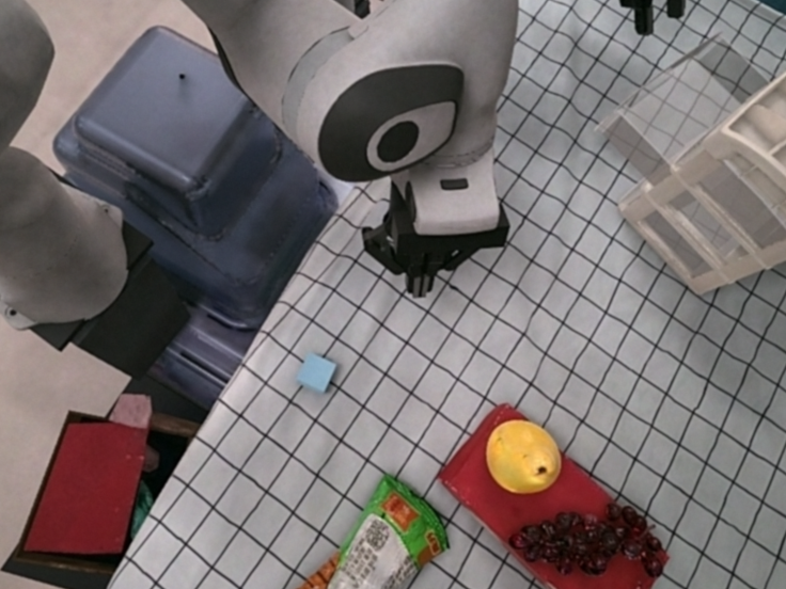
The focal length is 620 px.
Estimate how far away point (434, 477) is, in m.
0.732
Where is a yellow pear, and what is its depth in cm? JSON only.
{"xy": [508, 456], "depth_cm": 64.0}
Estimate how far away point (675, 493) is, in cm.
74.6
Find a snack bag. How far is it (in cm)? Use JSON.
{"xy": [387, 525], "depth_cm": 67.1}
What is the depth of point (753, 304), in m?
0.831
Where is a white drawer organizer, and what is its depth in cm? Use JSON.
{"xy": [760, 161], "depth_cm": 63.6}
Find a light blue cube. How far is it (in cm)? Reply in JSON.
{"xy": [318, 367], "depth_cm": 72.5}
